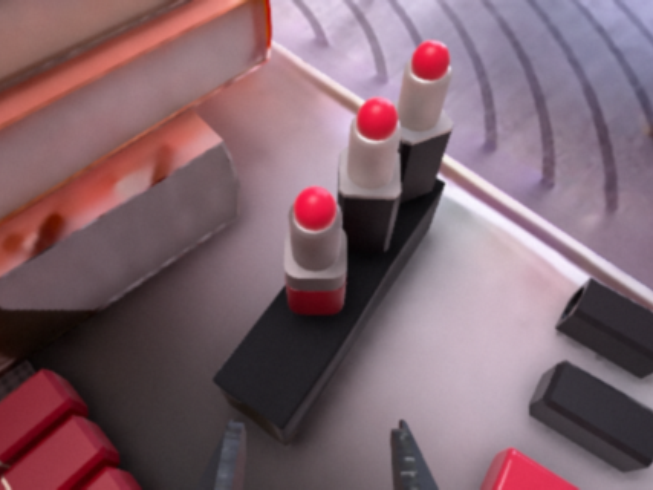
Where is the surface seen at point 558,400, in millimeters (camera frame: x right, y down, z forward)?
(85, 57, 179)

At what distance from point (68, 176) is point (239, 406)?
110 mm

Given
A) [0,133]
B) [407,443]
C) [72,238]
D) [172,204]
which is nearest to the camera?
[407,443]

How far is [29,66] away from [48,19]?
1.7 cm

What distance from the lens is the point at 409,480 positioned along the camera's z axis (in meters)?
0.094

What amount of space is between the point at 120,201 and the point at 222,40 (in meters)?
0.077

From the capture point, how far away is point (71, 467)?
165mm

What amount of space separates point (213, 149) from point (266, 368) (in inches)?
3.58

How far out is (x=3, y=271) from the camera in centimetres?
16.6

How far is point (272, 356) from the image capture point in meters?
0.170

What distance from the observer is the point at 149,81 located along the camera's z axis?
0.184 m

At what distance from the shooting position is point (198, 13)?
183 mm

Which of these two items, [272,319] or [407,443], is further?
[272,319]

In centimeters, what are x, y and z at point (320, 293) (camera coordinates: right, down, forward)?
(-0.2, 1.6, 16.0)

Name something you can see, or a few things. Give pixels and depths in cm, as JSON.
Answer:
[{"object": "black box", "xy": [295, 348], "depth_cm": 17.1}, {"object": "lipstick", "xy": [357, 175], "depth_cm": 15.5}, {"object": "book", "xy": [191, 175], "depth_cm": 20.0}]

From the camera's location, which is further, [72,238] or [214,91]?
[214,91]

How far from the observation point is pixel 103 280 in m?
0.206

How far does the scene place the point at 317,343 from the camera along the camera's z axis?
0.173 meters
